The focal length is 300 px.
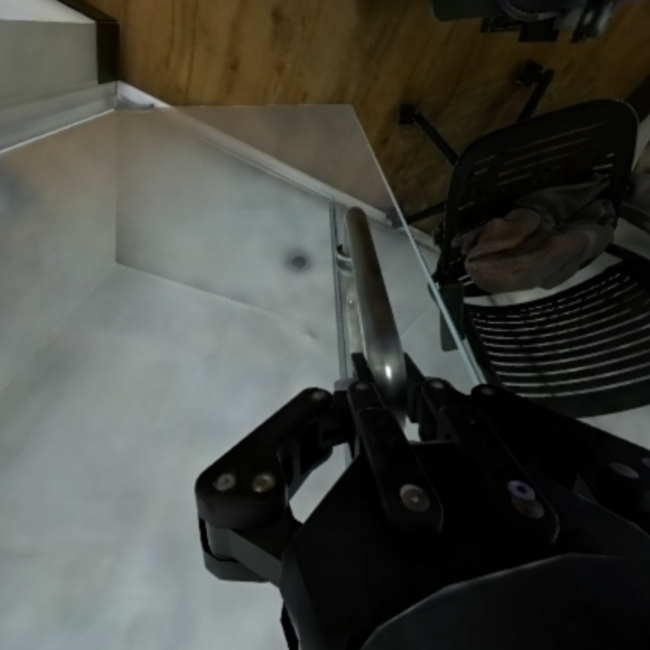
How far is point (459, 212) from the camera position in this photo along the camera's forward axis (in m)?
0.745

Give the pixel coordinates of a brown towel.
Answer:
(504, 251)

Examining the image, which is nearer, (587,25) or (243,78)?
(587,25)

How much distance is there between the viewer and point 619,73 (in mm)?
913

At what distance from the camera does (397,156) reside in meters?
1.087

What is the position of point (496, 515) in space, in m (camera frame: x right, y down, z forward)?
(0.039, 0.042, 0.067)

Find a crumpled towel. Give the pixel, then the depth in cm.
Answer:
[569,198], 71.2 cm

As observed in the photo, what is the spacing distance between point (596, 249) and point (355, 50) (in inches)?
35.01

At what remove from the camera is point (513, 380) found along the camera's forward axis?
0.707 meters

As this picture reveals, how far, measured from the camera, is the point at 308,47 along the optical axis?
2.859 ft

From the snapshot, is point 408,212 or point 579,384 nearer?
point 579,384

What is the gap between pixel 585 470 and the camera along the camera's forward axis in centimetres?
8.6

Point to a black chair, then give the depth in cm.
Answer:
(496, 204), 75.7 cm

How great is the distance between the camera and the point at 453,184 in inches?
26.91

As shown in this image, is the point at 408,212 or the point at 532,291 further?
the point at 408,212

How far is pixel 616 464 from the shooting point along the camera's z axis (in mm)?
81

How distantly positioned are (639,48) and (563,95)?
8.37 inches

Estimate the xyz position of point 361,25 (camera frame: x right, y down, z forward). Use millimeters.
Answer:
(112, -879, 837)

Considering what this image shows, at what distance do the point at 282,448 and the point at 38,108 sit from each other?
40.25 inches

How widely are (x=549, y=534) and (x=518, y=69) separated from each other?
1.339m
